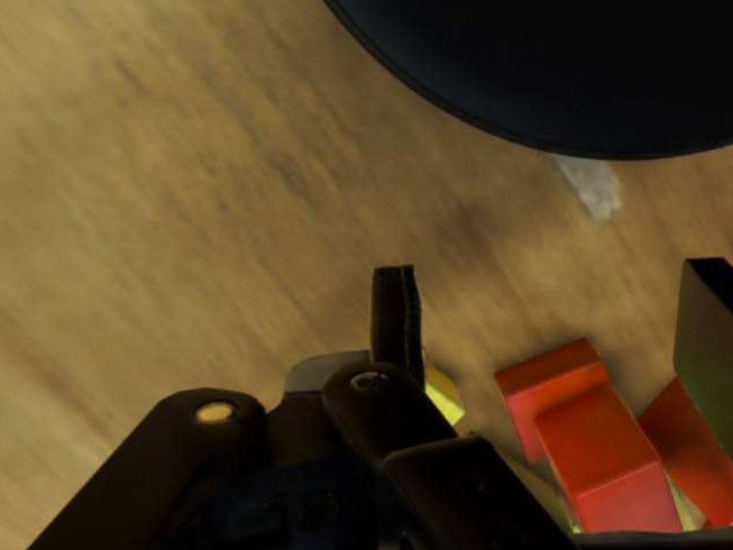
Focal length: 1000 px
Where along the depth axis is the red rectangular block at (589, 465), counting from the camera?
Approx. 10.9 inches.
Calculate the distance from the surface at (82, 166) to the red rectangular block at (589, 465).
Approx. 6.3 inches.
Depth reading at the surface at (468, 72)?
Approx. 9.1 inches.
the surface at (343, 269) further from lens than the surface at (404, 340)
Yes.
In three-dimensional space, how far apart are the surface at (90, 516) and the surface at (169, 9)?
Approx. 7.3 inches.
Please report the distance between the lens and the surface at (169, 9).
Approx. 10.2 inches.
